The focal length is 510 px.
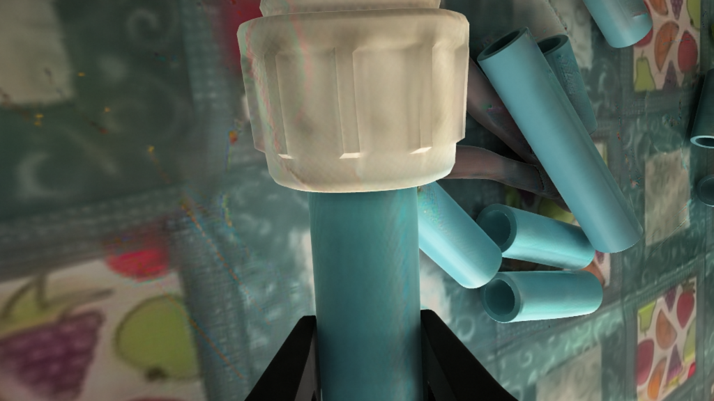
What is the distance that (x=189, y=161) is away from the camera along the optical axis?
142mm

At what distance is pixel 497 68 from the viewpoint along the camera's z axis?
186 mm

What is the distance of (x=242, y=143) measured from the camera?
15.1 cm

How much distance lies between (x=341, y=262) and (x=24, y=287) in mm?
84

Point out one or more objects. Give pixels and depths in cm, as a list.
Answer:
- white pipe coupling [353,108]: 7.6 cm
- blue pipe [552,136]: 19.4 cm

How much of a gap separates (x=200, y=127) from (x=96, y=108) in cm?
2.6

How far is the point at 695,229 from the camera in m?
0.344

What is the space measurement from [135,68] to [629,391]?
322 millimetres

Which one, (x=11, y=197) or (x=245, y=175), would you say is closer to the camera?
(x=11, y=197)

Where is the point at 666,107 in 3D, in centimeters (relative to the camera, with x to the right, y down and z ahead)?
(18.5, -5.6, 30.4)

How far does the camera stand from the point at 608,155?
0.271 m

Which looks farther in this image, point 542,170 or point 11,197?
point 542,170

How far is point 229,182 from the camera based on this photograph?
150 millimetres

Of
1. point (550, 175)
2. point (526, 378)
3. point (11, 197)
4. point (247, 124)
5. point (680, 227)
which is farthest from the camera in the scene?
point (680, 227)

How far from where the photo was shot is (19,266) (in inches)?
4.78

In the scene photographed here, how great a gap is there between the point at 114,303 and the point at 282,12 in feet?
0.309

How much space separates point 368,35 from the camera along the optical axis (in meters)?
0.074

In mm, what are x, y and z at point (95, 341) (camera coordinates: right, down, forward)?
(-68, 37, 133)
